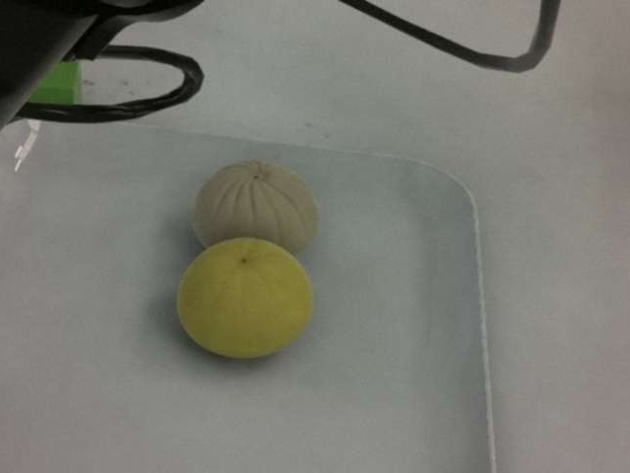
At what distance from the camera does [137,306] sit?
50.6cm

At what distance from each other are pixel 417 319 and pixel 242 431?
98 millimetres

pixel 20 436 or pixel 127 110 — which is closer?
pixel 127 110

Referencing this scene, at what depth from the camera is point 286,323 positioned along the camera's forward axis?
474mm

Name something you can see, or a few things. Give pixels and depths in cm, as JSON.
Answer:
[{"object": "yellow steamed bun", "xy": [240, 295], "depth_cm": 46.9}]

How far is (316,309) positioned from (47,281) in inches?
4.43

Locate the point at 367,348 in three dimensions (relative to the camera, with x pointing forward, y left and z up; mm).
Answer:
(502, -21, -46)

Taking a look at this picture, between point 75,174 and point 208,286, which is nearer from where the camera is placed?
point 208,286

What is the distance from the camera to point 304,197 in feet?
1.709

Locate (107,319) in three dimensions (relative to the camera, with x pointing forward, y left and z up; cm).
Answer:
(49.9, 8.4, -3.4)

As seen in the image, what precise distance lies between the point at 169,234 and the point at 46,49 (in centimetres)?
31.6

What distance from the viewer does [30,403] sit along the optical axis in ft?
1.507

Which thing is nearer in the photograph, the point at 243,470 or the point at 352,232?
the point at 243,470

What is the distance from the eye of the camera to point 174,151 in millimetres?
577

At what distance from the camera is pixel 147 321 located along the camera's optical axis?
500 millimetres

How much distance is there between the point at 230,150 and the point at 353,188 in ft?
0.199

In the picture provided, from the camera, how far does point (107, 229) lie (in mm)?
543

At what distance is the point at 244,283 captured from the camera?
1.544 ft
